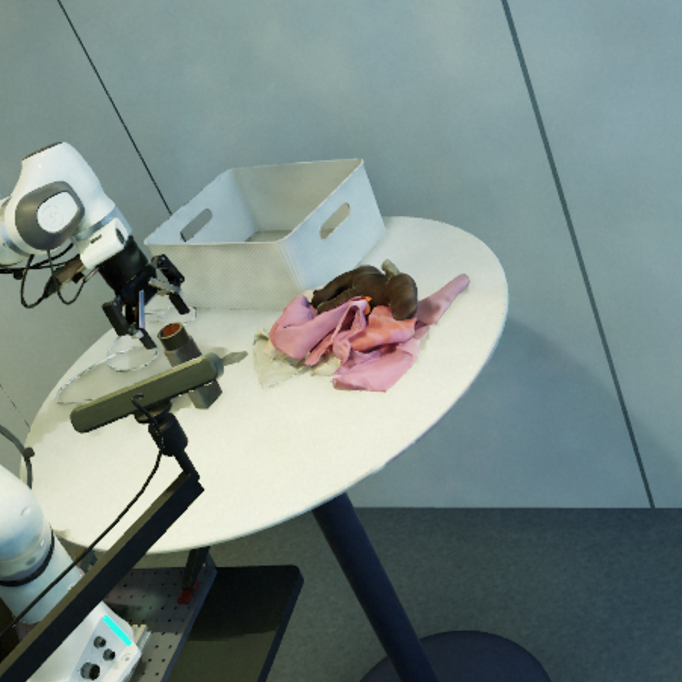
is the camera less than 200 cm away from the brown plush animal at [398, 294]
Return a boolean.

true

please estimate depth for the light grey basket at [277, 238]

219 cm

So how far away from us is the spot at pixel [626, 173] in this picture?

211 cm

